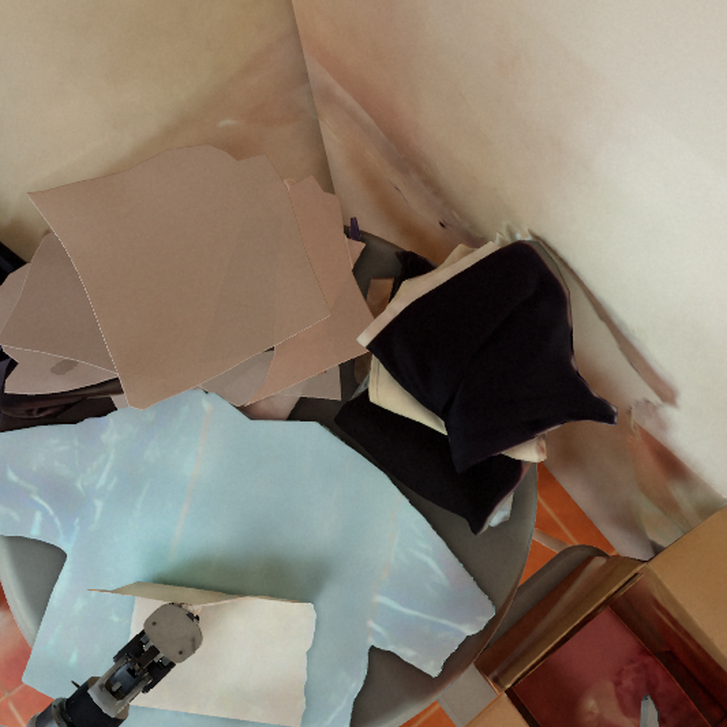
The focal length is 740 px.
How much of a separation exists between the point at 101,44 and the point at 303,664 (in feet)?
2.514

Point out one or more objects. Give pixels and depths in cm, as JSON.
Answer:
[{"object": "large tan sheet", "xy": [172, 238], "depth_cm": 99.4}, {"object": "black garment", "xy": [491, 362], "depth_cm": 78.9}, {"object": "cream folded garment", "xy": [388, 397], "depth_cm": 85.4}, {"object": "light blue garment", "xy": [336, 555], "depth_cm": 90.5}]

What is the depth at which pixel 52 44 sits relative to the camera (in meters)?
0.837

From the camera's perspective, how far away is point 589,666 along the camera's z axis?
1.039 metres

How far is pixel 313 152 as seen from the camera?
4.562ft

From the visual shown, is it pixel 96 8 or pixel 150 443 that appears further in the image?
pixel 150 443

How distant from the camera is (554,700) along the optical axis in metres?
1.039

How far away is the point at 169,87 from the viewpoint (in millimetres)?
1010

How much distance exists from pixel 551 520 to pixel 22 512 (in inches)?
41.75

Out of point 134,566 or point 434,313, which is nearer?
point 434,313

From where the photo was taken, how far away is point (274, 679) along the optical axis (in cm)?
87.3

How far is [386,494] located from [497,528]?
0.474 ft

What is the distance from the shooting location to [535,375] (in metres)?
0.783

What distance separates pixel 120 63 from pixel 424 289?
1.530 ft

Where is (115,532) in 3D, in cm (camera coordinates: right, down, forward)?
(-31.3, 21.5, 92.9)

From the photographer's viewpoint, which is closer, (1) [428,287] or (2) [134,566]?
(1) [428,287]

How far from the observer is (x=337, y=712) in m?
0.862

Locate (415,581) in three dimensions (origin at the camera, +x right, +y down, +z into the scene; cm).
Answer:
(6.4, 26.9, 89.1)
